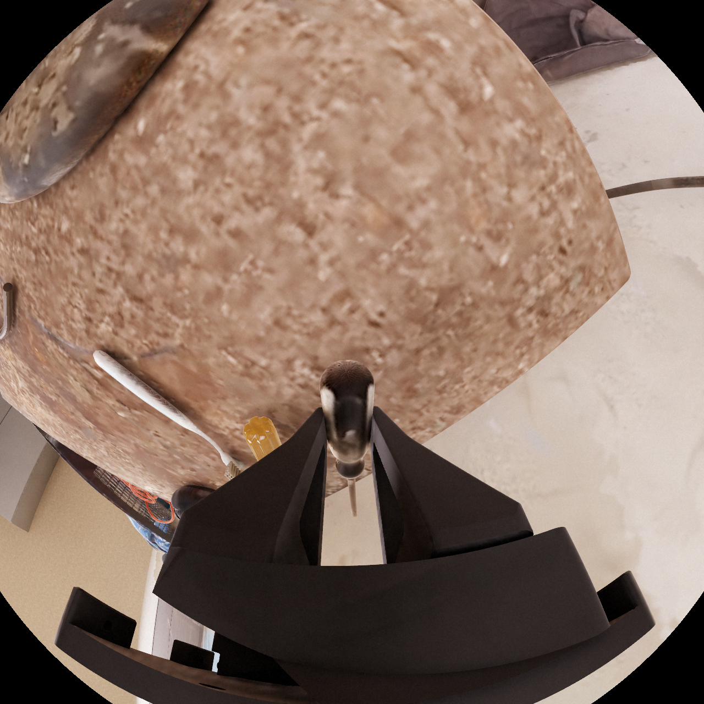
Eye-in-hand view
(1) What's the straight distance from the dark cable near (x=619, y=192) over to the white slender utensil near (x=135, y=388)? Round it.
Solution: 34 cm
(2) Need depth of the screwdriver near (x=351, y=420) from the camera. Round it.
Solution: 10 cm
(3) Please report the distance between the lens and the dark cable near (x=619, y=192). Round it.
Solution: 13 cm
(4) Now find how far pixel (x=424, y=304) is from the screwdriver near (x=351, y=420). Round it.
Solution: 5 cm
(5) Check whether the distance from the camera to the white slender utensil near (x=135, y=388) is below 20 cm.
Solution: Yes
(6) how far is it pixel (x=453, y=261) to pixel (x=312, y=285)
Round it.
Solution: 5 cm
